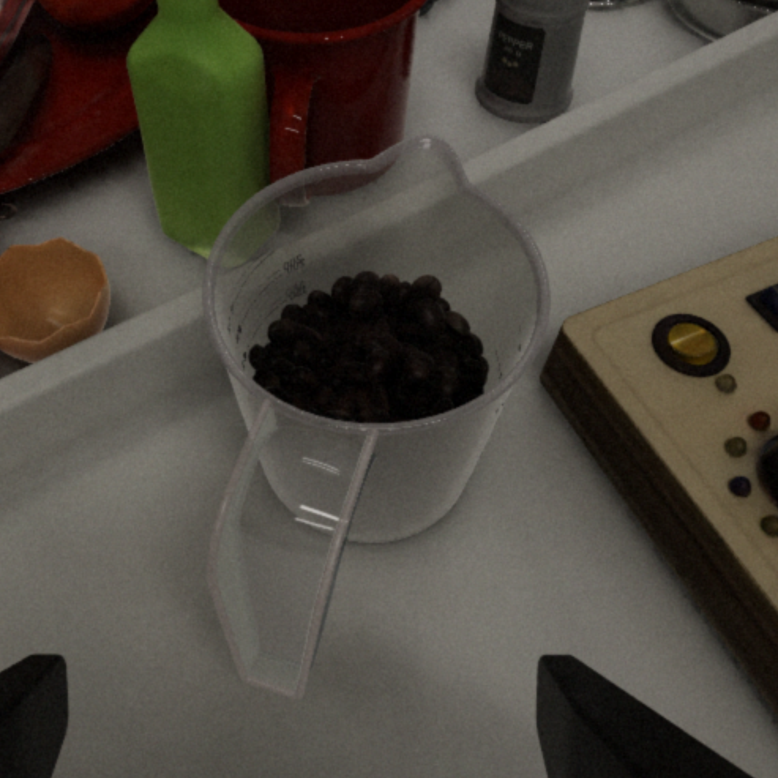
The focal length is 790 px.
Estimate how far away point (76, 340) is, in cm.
25.7
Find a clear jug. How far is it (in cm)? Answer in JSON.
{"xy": [415, 475], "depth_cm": 19.0}
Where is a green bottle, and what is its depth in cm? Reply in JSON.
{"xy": [188, 172], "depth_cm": 27.3}
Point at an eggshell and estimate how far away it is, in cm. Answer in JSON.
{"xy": [19, 289], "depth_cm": 28.0}
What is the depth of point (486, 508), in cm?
24.2
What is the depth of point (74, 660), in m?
0.215
